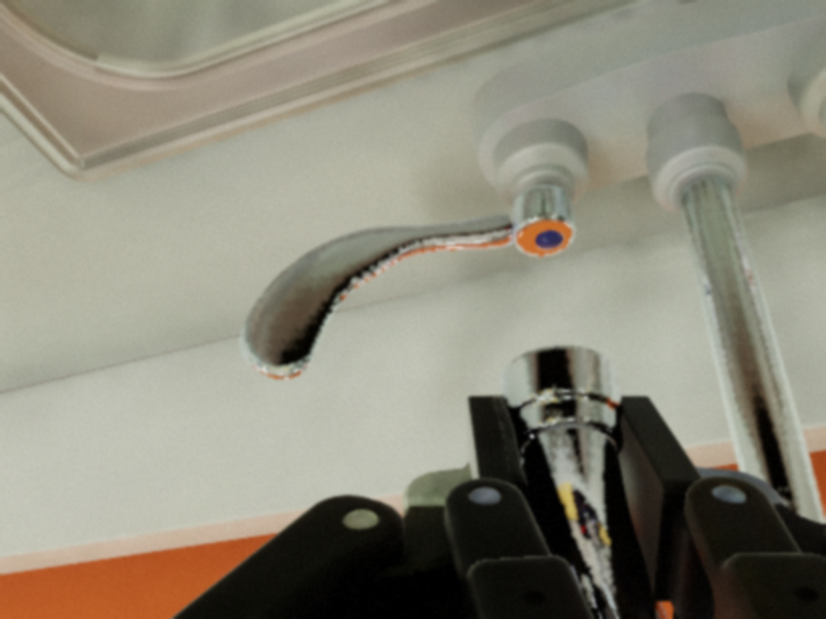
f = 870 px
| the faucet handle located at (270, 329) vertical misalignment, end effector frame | 1.5 centimetres down |
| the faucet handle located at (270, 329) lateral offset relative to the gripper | 7.5 centimetres left |
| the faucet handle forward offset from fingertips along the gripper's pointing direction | 11.4 centimetres |
